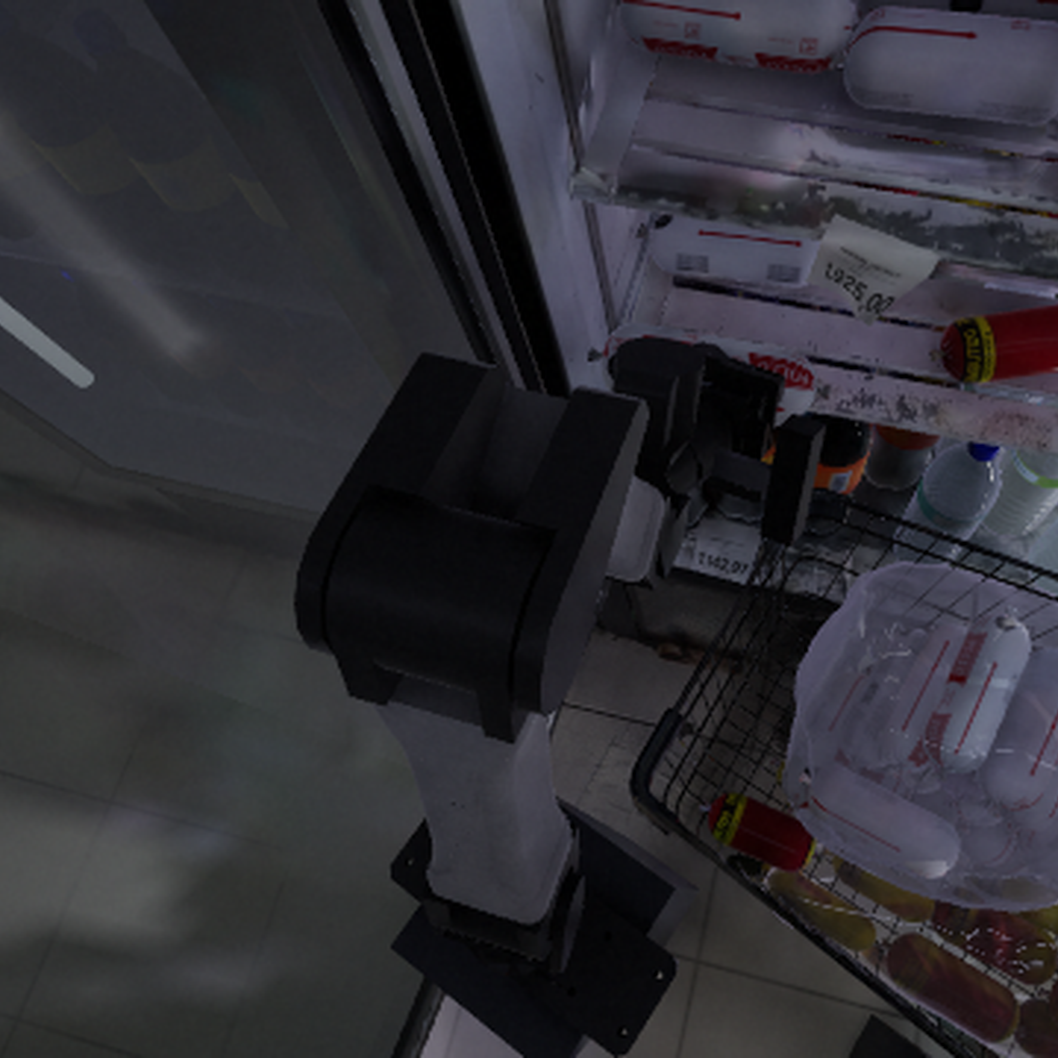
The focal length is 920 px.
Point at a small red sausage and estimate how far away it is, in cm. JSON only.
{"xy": [762, 833], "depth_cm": 106.9}
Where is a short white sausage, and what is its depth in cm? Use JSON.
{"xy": [1012, 66], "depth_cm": 66.3}
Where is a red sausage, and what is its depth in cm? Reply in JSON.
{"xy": [1024, 333], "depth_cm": 85.0}
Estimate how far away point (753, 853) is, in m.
1.076
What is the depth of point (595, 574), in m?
0.341
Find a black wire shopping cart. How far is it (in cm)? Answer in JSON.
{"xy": [642, 768], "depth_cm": 84.6}
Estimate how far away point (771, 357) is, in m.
0.763
